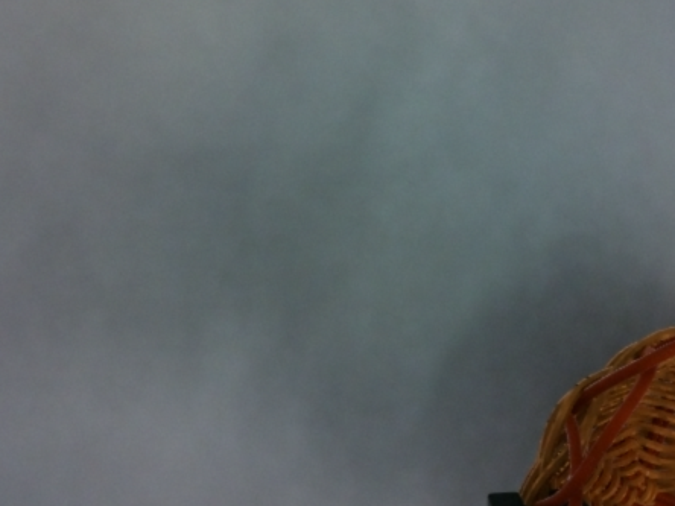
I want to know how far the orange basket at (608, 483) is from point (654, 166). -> 109 millimetres
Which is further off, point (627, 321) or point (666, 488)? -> point (627, 321)
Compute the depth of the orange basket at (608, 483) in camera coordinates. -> 213 millimetres
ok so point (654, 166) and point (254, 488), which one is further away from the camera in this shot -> point (654, 166)
